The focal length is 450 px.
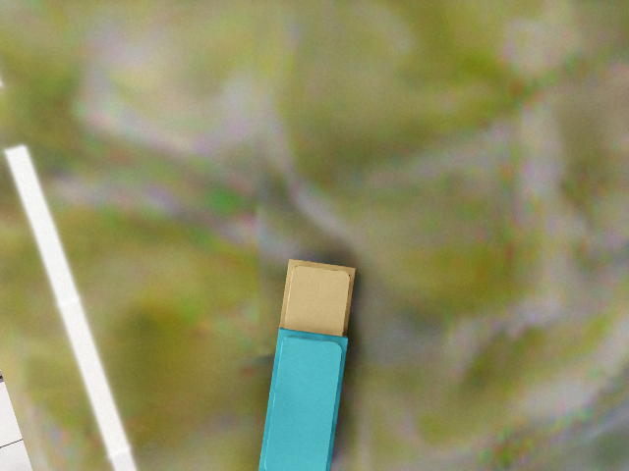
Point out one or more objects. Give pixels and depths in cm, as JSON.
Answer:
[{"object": "cyan toy block", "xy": [315, 379], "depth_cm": 9.9}, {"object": "tan toy block", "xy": [306, 292], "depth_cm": 10.3}]

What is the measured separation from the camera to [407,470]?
10.7 centimetres

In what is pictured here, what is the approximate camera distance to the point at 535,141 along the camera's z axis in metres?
0.11

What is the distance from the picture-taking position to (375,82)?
11.2 centimetres

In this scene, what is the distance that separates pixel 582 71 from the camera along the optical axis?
114mm

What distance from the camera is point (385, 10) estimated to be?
0.11m

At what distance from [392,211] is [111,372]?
0.252ft

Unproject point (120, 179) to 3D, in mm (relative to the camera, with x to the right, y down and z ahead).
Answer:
(-46, -14, 108)

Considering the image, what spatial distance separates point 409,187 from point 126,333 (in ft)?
0.25

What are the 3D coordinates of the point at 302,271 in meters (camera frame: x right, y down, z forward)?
(-0.003, 0.008, 0.103)

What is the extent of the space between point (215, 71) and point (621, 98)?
0.335 feet

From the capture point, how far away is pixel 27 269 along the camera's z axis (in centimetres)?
10.6

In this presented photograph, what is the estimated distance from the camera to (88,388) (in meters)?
0.10

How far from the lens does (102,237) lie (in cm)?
10.7

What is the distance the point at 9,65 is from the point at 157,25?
0.119 feet
